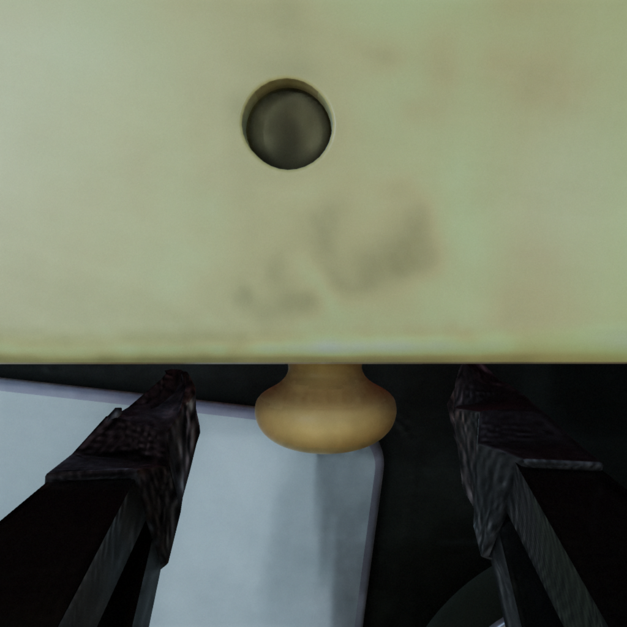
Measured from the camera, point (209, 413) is 17.4 centimetres away.
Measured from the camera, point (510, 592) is 10.3 centimetres away.
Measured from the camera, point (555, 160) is 6.7 centimetres away.
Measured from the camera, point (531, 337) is 6.8 centimetres away.
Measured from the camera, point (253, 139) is 7.0 centimetres away.
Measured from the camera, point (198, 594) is 17.8 centimetres away.
